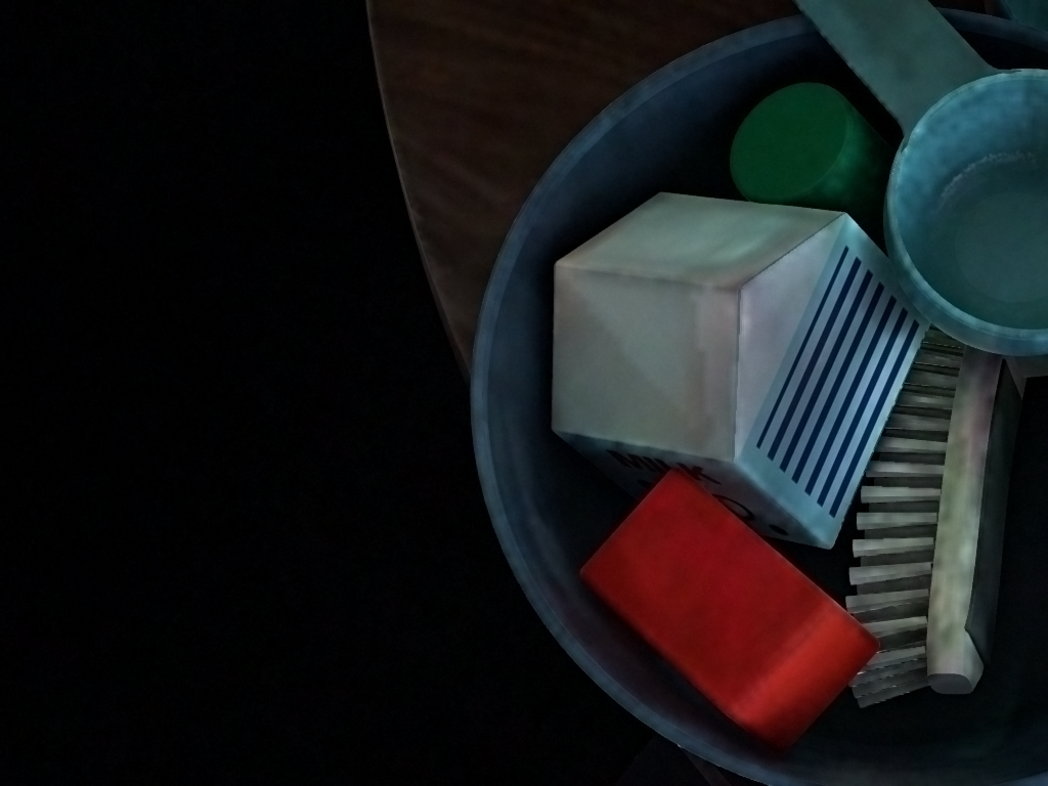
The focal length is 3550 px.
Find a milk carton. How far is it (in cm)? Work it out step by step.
Pixel: (732, 333)
Edges: (553, 308), (897, 398)
Span in pixels = sqrt((897 - 553)**2 + (398 - 308)**2) = 356 px
Actual span ~ 7.7 cm
Distance from the camera = focal length * actual span / span in pixels = 3550 * 7.7 / 356 = 76.8 cm
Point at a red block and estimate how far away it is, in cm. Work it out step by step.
Pixel: (706, 615)
Edges: (625, 519), (830, 702)
Span in pixels = sqrt((830 - 625)**2 + (702 - 519)**2) = 275 px
Actual span ~ 5.8 cm
Distance from the camera = focal length * actual span / span in pixels = 3550 * 5.8 / 275 = 74.9 cm
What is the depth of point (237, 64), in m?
2.041
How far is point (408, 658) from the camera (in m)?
1.911
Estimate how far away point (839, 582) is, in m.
0.785
